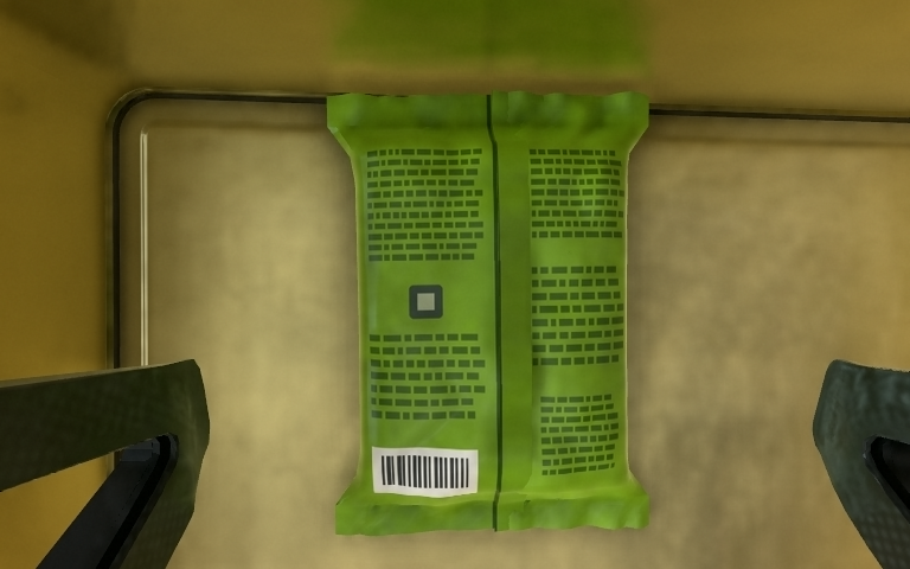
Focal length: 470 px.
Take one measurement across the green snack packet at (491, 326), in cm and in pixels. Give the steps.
Physical size ≈ 11.7 cm
Opposite edges: (487, 94), (496, 530)
Size in the image = √((496 - 487)² + (530 - 94)²) = 436 px
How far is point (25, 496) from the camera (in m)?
0.109
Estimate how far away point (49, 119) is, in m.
0.114
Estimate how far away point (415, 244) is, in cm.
11.2
